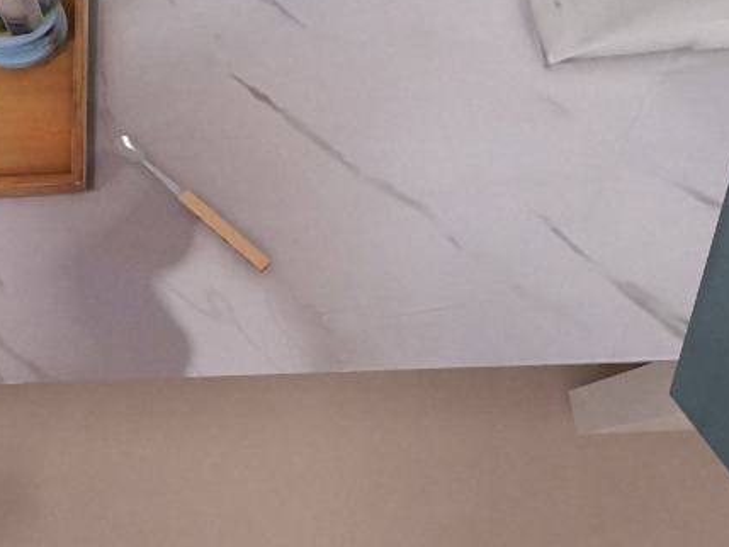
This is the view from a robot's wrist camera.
[request] How far back from the lens is the small spoon at (133, 148)?
[reply] I'd say 53.2 cm.
[request] Which is nearer to us in this shot, pixel (712, 347) or pixel (646, 46)?
[reply] That would be pixel (712, 347).
[request] Pixel (636, 422) — depth?
[reply] Depth: 112.2 cm.
[request] Depth to pixel (721, 277), please.
[reply] 7.2 cm, roughly.
